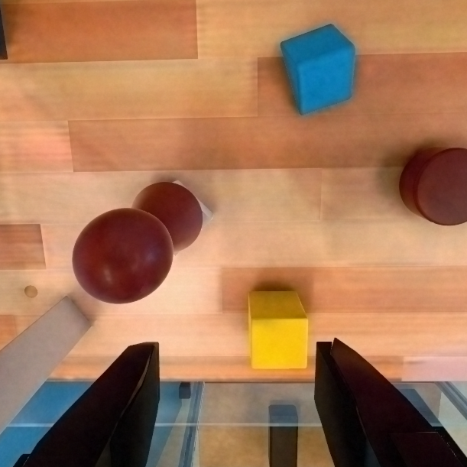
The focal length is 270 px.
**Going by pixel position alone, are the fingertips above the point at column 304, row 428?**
Yes.

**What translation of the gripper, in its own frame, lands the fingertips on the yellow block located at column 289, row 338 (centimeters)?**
It's 2.7 cm right, 2.0 cm down and 4.2 cm forward in the gripper's frame.

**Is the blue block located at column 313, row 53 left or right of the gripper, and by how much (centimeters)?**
Something like 3.7 cm right.

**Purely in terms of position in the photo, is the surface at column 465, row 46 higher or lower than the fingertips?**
In the photo, the surface at column 465, row 46 appears higher than the fingertips.

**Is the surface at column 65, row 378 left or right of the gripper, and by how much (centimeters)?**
Something like 11.3 cm left.

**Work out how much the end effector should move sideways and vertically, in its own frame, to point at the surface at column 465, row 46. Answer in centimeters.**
In the gripper frame, pointing the fingers straight at the surface at column 465, row 46 calls for a shift of 12.1 cm right and 13.1 cm up.

